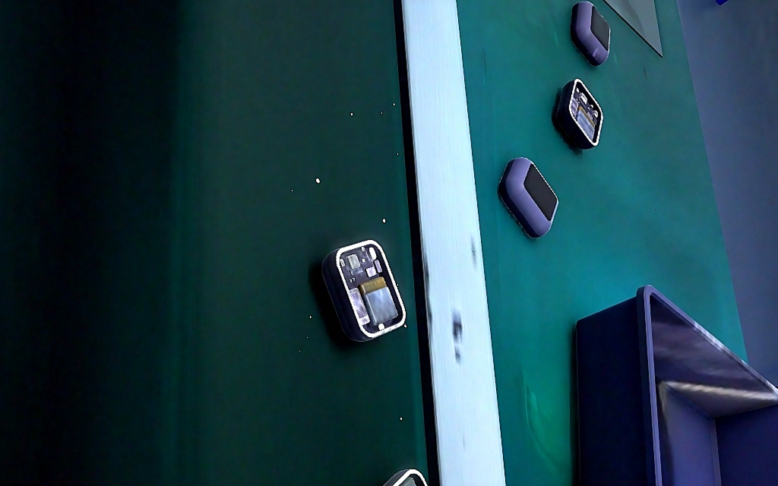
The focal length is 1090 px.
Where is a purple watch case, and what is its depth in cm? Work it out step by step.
Pixel: (529, 203)
Edges: (506, 165), (550, 227)
Apparent size = √((550 - 506)² + (227 - 165)²) = 76 px
Actual size ≈ 4.7 cm
Depth = focal length · actual size / apparent size = 1090 · 4.7 / 76 = 67.4 cm
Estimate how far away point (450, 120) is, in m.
0.630
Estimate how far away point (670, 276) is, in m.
0.824
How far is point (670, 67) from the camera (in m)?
0.966
